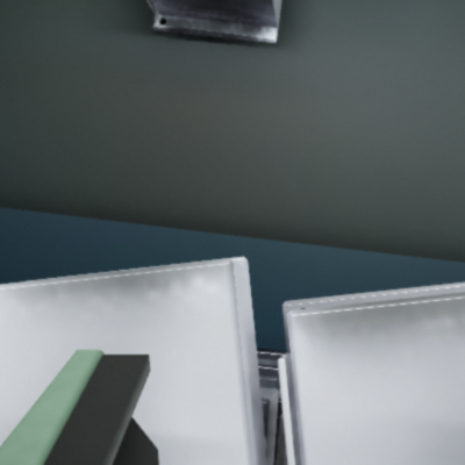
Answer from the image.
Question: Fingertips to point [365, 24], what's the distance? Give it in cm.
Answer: About 23.0 centimetres straight-line.

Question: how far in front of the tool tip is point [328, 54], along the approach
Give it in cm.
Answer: 22.1 centimetres along the approach axis.

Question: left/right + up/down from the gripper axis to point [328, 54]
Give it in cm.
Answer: You'd move 0.3 centimetres left and 2.6 centimetres up.

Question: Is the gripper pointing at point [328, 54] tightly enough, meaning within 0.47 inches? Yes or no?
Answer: No.

